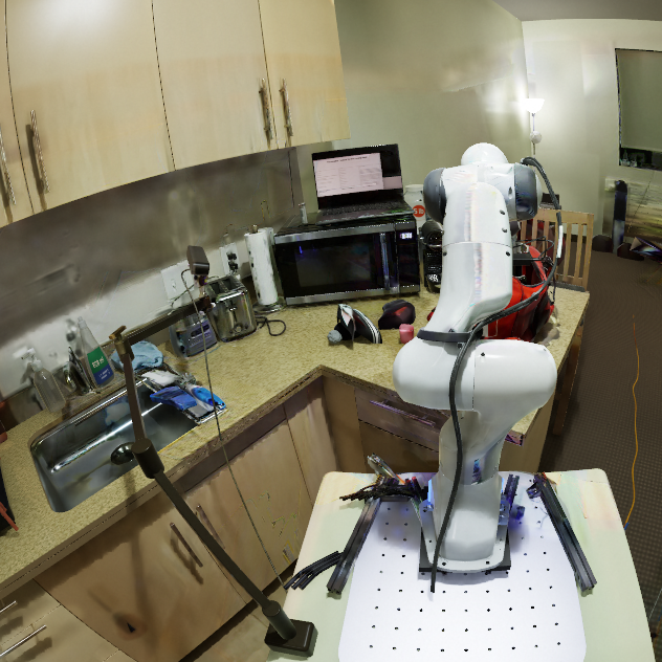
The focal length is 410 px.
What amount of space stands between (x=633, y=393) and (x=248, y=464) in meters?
2.183

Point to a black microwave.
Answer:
(354,250)

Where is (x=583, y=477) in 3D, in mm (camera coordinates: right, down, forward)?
(585, 348, 782)

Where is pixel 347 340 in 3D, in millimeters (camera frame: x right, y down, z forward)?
(51, 31, 1274)

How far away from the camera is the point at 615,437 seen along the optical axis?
1698 millimetres

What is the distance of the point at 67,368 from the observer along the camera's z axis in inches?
39.10

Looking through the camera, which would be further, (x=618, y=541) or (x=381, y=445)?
(x=381, y=445)

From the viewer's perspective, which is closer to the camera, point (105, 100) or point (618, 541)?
point (618, 541)

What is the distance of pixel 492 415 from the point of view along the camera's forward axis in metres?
0.557

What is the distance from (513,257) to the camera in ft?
3.332

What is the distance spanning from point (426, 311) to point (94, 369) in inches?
44.68

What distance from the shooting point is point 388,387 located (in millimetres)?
1029

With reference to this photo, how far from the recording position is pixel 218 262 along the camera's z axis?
62.32 inches

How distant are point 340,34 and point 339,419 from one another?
186.5 cm

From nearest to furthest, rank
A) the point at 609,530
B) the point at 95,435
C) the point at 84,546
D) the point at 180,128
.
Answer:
the point at 609,530
the point at 84,546
the point at 180,128
the point at 95,435

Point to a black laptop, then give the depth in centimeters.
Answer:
[367,180], 158.5 centimeters

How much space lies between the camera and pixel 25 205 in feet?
2.466

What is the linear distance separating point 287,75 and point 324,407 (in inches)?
44.69

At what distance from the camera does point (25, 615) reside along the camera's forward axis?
0.609m
